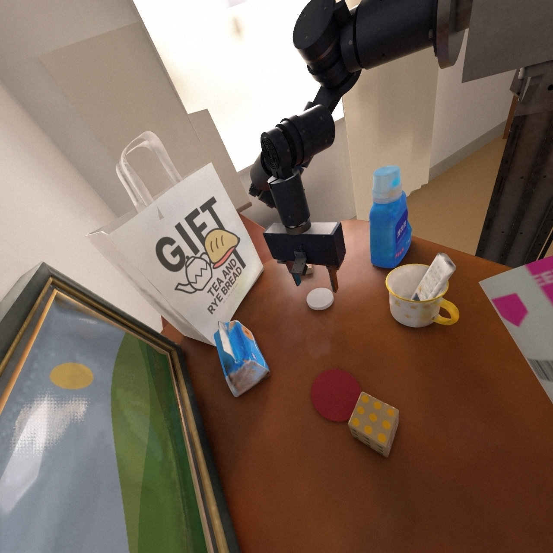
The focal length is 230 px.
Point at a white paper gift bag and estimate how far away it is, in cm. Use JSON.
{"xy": [162, 242], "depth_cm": 47.5}
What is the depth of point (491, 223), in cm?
67.6
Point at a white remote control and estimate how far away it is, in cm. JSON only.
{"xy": [442, 260], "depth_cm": 40.2}
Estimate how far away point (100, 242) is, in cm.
43.6
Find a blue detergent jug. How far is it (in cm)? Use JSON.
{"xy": [386, 237], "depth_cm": 54.0}
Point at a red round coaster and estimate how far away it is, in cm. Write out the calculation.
Location: (335, 384)
Edge pixels: (324, 417), (344, 370)
Span in the image = sqrt((344 - 324)^2 + (417 - 370)^2) = 51 px
Physical span: about 9.1 cm
Distance from the camera = focal length * physical span / span in the image = 230 * 9.1 / 51 = 41.0 cm
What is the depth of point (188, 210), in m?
0.527
